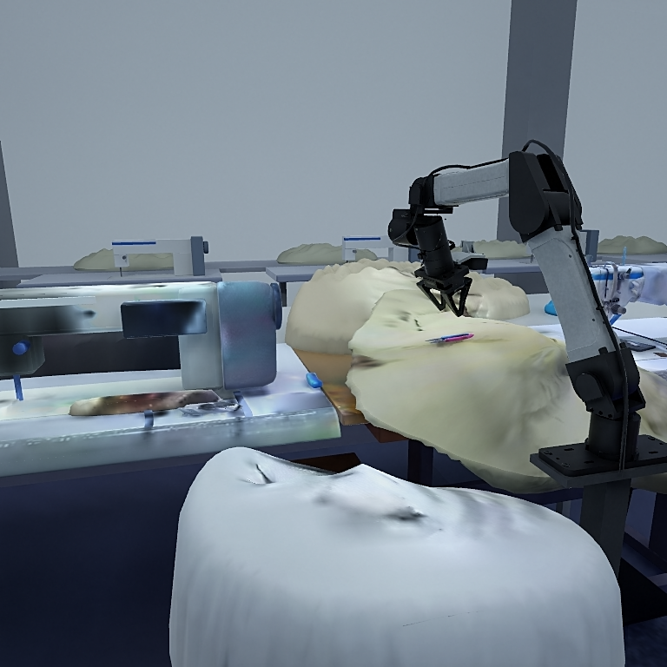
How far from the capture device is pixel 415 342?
113.0 centimetres

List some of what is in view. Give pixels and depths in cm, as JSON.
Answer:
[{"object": "fabric scrap", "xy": [202, 396], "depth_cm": 96.5}]

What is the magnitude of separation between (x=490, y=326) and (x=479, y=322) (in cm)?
5.7

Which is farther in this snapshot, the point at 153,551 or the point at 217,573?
the point at 153,551

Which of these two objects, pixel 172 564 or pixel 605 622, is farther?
pixel 172 564

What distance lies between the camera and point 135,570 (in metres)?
1.63

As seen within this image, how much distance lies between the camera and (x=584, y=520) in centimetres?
77.1

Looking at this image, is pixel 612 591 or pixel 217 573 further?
pixel 612 591

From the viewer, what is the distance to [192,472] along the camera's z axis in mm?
2251

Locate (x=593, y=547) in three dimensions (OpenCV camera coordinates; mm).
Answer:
(295, 243, 579)

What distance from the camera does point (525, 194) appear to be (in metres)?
0.75

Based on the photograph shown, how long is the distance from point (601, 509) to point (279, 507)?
1.564ft

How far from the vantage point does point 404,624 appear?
0.43 metres

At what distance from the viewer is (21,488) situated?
2.12 meters

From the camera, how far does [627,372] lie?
710 mm

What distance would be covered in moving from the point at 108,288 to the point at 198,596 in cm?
64.3

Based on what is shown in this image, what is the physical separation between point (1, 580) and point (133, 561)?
1.271 ft

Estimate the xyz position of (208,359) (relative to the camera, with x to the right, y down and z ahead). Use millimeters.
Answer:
(-248, 51, 1016)
